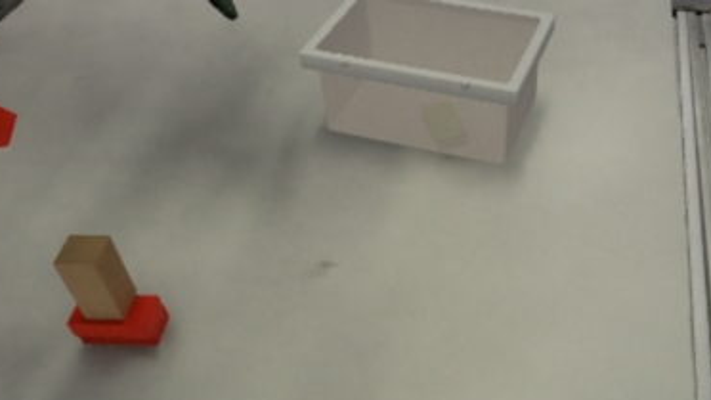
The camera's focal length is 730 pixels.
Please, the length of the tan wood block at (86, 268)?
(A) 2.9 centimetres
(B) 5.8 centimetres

(B) 5.8 centimetres

